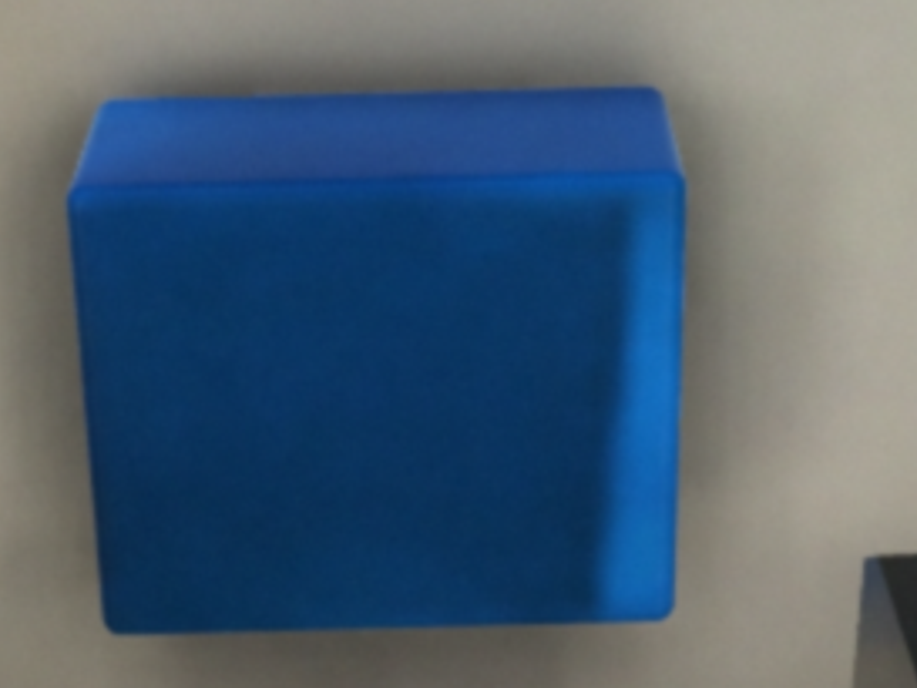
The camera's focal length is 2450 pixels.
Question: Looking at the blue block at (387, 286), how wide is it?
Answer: 3.4 cm

